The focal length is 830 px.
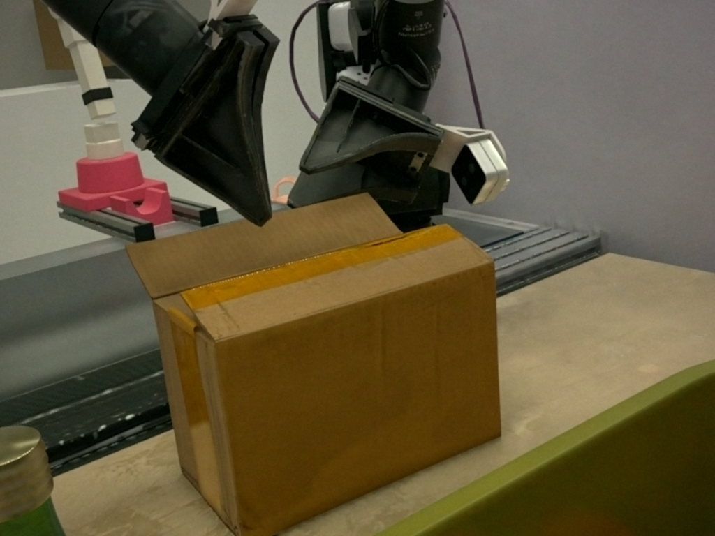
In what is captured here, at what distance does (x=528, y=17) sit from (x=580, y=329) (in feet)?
1.534

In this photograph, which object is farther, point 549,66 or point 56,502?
point 549,66

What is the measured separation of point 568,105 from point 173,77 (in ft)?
2.215

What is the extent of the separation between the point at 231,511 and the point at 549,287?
20.00 inches

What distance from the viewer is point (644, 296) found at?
0.860 meters

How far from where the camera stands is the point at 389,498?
21.65 inches

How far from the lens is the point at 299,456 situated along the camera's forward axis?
1.698ft

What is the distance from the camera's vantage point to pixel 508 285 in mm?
979

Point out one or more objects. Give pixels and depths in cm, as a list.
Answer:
- brown cardboard box (369, 375): 53.4 cm

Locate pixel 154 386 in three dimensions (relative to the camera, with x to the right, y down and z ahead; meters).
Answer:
(-0.181, 0.105, 0.742)

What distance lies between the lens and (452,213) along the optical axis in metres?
1.228

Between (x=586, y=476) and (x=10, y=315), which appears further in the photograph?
(x=10, y=315)

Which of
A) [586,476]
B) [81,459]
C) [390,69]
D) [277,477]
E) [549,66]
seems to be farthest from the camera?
[549,66]

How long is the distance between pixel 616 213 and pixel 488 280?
527 millimetres

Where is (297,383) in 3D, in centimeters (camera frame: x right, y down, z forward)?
(-3.6, 7.0, 50.6)

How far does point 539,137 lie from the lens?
1.102m

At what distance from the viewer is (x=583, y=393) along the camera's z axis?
668 millimetres

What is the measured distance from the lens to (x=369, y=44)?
0.793 meters
